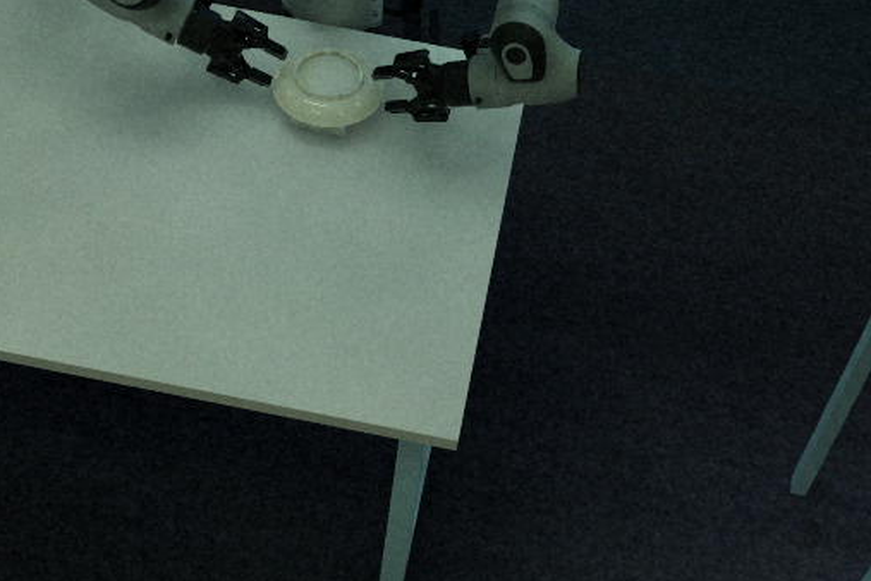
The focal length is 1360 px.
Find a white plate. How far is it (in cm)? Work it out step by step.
Position in the image: (346, 102)
Edge pixels: (273, 87), (383, 87)
Size in pixels = 383 - 273 = 110 px
Actual size ~ 18.0 cm
Depth = focal length * actual size / size in pixels = 1360 * 18.0 / 110 = 222.5 cm
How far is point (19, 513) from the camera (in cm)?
257.8
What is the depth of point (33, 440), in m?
2.69
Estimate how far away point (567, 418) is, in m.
2.85
